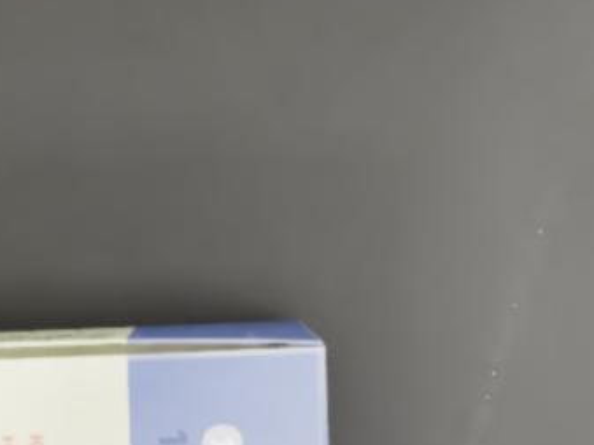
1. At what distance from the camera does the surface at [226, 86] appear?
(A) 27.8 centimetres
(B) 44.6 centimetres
A
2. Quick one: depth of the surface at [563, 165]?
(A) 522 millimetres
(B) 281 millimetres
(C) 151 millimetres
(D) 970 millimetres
B
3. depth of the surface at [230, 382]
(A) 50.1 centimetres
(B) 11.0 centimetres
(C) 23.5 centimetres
C
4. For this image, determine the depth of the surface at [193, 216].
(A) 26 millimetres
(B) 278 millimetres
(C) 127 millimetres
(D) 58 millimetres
B
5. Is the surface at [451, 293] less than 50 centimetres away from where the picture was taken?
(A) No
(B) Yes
B
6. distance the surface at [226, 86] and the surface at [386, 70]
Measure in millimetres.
23 millimetres
